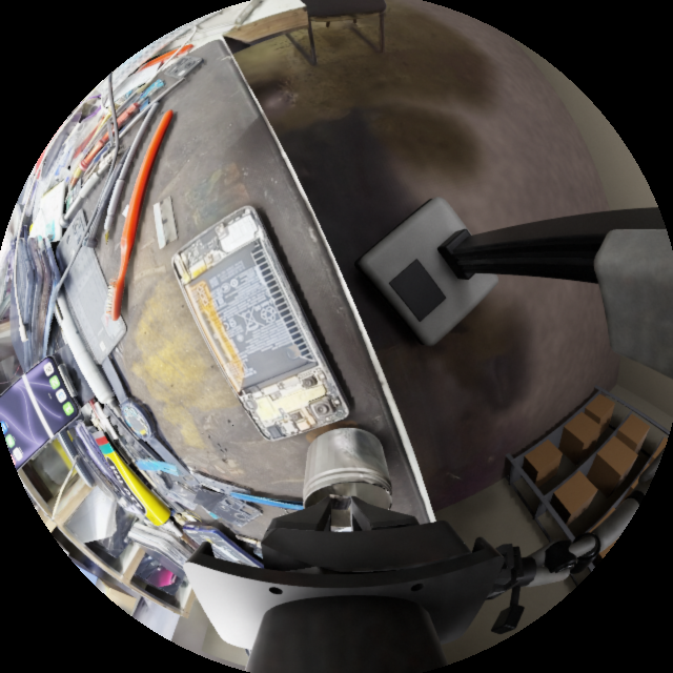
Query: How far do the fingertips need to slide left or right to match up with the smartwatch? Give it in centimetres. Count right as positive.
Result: -20.3
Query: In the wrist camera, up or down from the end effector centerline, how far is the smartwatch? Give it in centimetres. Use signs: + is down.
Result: -3.5
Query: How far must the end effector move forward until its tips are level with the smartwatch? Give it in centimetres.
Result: 3.0
